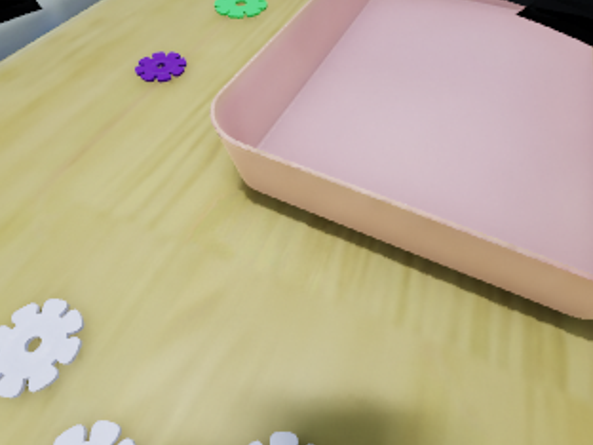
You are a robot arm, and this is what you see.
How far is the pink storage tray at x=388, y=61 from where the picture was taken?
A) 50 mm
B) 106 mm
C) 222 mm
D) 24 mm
C) 222 mm
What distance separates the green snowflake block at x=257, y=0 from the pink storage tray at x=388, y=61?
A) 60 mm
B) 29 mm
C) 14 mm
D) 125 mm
D) 125 mm
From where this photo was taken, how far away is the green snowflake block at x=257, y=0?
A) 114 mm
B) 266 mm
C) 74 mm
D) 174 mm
B) 266 mm
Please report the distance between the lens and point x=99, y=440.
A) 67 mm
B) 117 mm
B) 117 mm
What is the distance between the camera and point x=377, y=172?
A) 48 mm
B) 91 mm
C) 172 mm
C) 172 mm
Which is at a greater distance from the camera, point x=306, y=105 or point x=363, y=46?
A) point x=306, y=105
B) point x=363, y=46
B) point x=363, y=46
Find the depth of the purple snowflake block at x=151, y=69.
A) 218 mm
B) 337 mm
A) 218 mm
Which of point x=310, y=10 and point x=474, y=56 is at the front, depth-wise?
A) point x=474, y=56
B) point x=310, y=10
B) point x=310, y=10
